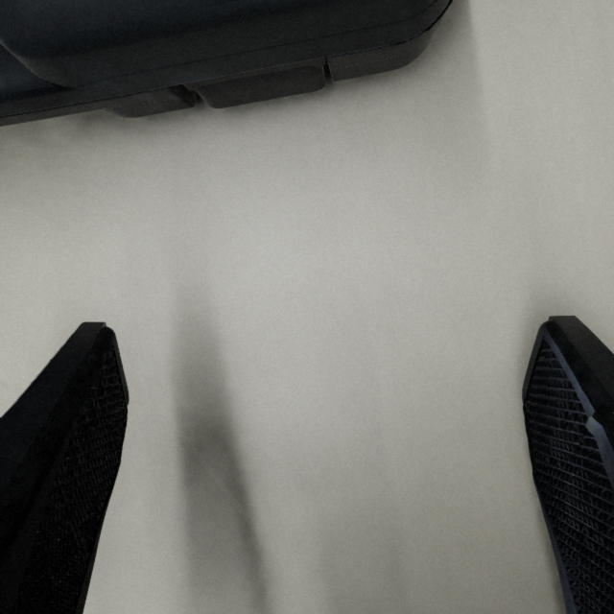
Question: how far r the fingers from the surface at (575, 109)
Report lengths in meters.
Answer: 0.09

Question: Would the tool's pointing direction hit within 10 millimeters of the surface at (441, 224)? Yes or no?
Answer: no

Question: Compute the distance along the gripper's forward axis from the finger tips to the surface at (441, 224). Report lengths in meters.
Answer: 0.04

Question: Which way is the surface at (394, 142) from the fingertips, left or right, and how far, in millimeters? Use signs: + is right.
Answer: 17

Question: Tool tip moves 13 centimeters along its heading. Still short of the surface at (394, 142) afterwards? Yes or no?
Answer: no

